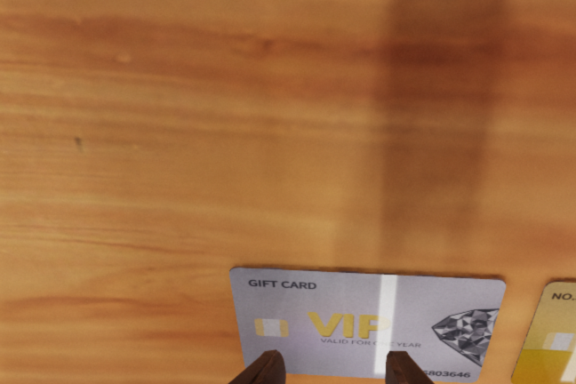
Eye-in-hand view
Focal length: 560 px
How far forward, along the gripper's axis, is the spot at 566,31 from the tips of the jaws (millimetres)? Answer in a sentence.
I'd say 36 millimeters.
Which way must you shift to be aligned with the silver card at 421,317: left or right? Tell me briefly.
Right.
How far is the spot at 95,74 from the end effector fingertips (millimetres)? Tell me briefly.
Looks like 87 millimeters.
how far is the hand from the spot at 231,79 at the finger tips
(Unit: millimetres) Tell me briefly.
Approximately 69 millimeters.
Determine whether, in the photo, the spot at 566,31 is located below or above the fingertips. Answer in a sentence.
In the photo, the spot at 566,31 is above the fingertips.
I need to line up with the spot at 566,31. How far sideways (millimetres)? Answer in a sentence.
I'd say 51 millimeters right.
